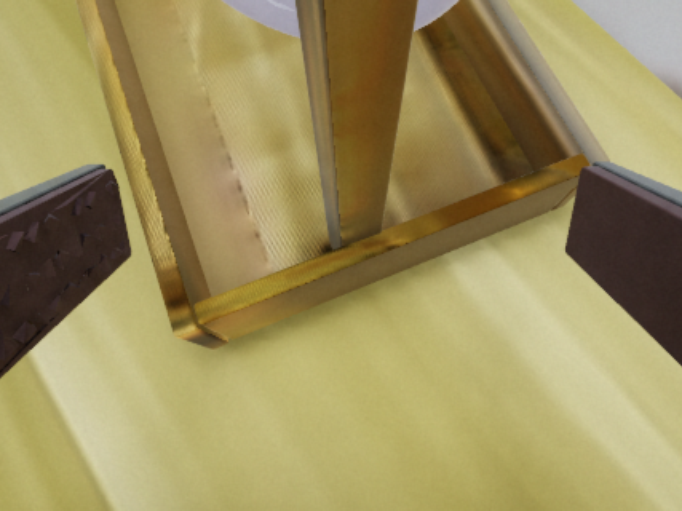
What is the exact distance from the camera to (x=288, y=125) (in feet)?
0.63

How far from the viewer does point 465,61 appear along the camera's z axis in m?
0.20

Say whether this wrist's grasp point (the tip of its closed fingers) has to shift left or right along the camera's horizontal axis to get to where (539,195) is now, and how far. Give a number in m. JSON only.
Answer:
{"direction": "right", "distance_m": 0.064}

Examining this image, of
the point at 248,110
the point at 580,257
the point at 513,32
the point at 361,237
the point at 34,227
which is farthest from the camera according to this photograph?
the point at 248,110

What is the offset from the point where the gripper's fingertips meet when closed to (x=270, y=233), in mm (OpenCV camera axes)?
(-29, 1, 79)

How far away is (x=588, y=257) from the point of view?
0.291 feet

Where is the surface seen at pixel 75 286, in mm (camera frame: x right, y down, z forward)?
(-45, 5, 81)

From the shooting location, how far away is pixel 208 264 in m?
0.17

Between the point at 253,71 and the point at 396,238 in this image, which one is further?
the point at 253,71

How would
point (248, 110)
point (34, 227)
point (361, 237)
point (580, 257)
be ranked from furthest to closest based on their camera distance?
point (248, 110), point (361, 237), point (580, 257), point (34, 227)

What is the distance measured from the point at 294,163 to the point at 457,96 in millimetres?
75

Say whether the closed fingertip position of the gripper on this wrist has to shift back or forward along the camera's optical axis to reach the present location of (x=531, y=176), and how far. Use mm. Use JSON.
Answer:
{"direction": "forward", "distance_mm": 49}

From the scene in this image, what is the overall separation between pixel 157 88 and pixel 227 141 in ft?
0.13

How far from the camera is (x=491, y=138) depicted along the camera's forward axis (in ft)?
0.61

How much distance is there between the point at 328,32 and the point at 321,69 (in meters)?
0.01

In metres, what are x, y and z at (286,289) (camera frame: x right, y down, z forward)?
(-0.016, 0.010, 0.138)

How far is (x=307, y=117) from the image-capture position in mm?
192

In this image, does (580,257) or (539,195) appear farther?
(539,195)

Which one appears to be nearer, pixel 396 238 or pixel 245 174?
pixel 396 238

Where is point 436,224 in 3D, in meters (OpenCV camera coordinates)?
(0.030, -0.010, 0.142)

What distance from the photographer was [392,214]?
177 mm

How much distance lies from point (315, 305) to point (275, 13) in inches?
3.95

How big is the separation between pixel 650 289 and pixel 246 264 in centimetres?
13.3

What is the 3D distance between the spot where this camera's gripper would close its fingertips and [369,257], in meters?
0.04

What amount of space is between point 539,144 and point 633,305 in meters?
0.11

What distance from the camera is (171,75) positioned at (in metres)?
0.20

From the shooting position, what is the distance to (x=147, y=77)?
200mm
